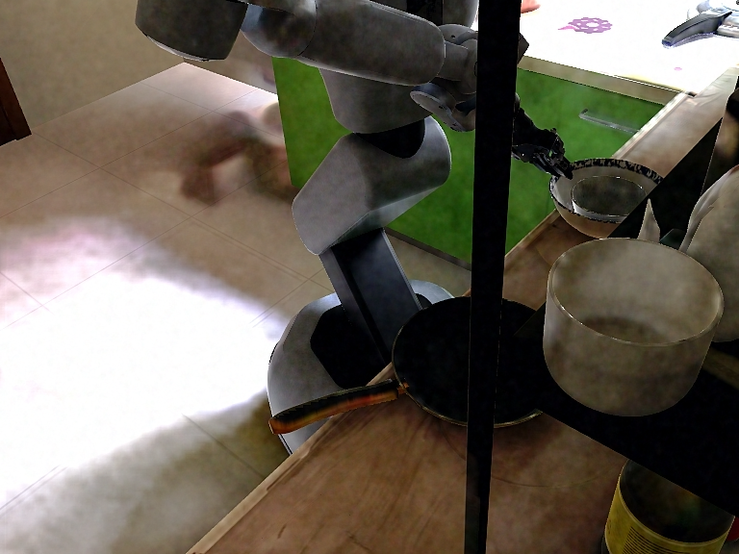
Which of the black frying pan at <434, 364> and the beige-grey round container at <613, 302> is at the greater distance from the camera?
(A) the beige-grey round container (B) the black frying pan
(B) the black frying pan
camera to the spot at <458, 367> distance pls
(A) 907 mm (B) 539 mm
(A) 907 mm
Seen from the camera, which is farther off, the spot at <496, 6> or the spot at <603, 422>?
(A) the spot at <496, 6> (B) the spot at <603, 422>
(B) the spot at <603, 422>
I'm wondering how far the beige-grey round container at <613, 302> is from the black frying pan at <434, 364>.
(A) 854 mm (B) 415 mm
(B) 415 mm
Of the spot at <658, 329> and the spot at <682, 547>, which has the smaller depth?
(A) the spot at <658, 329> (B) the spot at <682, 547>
(A) the spot at <658, 329>
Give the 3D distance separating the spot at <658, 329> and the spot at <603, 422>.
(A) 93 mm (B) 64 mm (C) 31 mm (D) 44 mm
(A) 93 mm
